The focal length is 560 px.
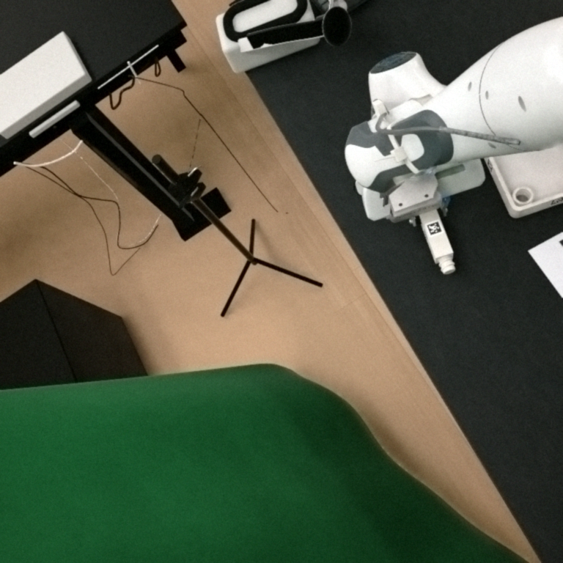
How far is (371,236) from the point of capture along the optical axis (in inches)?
40.85

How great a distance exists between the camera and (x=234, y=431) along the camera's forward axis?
109.2cm

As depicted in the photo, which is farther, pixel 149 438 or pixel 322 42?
pixel 322 42

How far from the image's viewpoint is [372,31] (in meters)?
1.168

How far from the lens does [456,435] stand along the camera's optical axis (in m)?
1.582

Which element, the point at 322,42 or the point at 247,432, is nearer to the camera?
the point at 247,432

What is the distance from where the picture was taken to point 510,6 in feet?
3.610

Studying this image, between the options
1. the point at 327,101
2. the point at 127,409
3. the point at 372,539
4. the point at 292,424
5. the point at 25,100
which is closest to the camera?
the point at 127,409

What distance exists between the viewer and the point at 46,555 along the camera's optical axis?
64.3cm

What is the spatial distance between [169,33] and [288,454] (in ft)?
3.249

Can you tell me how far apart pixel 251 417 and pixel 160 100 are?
1.501 m

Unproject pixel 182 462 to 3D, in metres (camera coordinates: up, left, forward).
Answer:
(-0.300, 0.164, 0.936)

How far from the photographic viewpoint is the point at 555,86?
43.9 cm

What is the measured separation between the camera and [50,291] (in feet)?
5.217

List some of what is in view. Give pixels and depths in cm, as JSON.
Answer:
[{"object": "headset", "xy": [241, 26], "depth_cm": 115.2}, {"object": "white desk leg", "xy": [429, 220], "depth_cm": 97.0}]

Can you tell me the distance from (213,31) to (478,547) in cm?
200.0

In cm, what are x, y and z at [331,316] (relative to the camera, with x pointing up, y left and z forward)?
(-11.0, -15.8, 177.7)

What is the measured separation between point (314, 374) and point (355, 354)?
0.143 m
